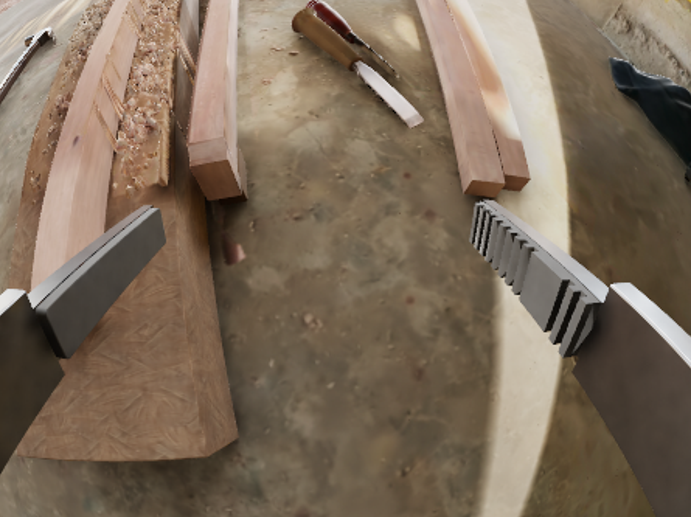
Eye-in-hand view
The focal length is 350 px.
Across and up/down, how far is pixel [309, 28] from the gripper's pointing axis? The gripper should go 1.2cm left and 12.6cm up.
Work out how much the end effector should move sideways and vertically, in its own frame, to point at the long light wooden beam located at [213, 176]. Go 8.2cm left and 2.6cm down.
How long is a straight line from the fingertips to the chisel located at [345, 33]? 41.6cm, roughly.
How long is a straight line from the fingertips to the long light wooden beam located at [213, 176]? 18.9cm, roughly.
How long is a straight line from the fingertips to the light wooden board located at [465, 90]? 34.2cm, roughly.
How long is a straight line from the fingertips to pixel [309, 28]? 40.5cm, roughly.
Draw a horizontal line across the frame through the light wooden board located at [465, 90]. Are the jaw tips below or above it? The jaw tips appear below the light wooden board located at [465, 90] in the frame.
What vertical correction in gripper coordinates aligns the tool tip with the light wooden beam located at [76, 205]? The gripper should go 2.2cm down.
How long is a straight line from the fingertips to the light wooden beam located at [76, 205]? 18.2cm, roughly.
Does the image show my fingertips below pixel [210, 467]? No.
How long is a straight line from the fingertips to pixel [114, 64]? 29.0cm, roughly.
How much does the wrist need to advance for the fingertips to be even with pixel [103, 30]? Roughly 24.7cm ahead of the tips.
